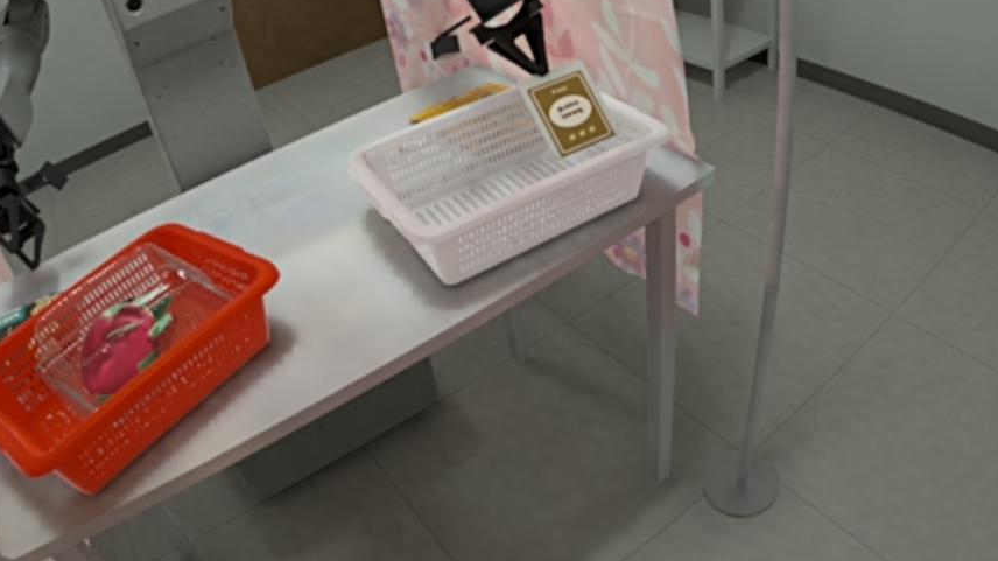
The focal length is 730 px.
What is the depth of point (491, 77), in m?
1.352
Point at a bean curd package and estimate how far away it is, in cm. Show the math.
Pixel: (578, 114)
Opposite edges: (549, 72), (588, 147)
Span in the image = √((588 − 549)² + (147 − 72)²) = 85 px
Actual span ≈ 10.9 cm
Distance = focal length × actual span / span in the image = 730 × 10.9 / 85 = 93.6 cm
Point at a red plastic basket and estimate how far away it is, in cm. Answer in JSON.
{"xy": [30, 458], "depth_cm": 58.4}
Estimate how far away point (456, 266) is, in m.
0.842
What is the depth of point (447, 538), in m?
1.370
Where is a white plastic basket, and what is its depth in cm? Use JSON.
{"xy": [444, 243], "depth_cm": 80.7}
